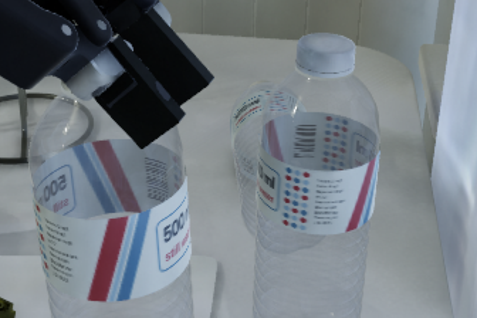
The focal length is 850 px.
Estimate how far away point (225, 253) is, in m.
0.590
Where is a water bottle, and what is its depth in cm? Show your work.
Position in the image: (314, 134)
Endpoints: (255, 191), (374, 195)
Size in pixels = √((374 - 255)² + (195 - 191)²) = 119 px
True size ≈ 6.3 cm
Distance = focal length · true size / size in pixels = 850 · 6.3 / 119 = 45.0 cm
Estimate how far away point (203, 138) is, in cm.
73.9
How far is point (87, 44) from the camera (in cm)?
29.8
